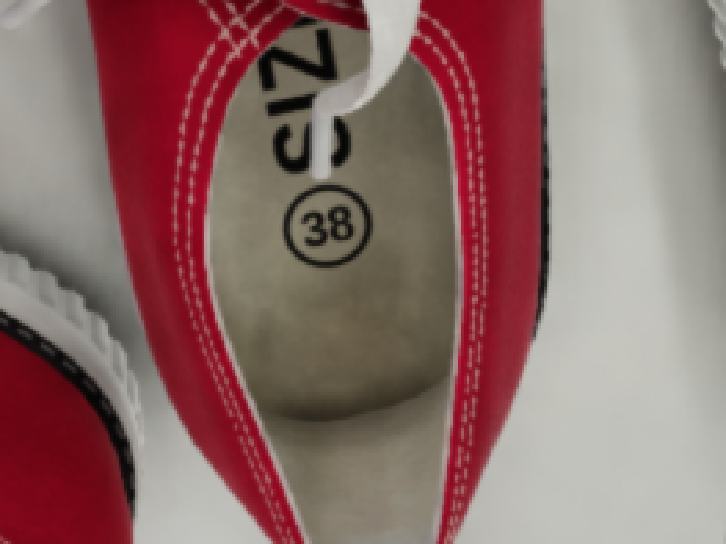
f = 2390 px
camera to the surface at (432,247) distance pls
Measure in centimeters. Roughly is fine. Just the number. 37
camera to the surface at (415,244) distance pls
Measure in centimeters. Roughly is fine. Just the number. 37
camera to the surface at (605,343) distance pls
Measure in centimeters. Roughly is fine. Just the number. 40
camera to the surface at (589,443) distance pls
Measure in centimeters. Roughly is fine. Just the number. 41
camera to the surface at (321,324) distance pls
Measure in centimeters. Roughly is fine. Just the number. 37
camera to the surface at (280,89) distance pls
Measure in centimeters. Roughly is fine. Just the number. 36
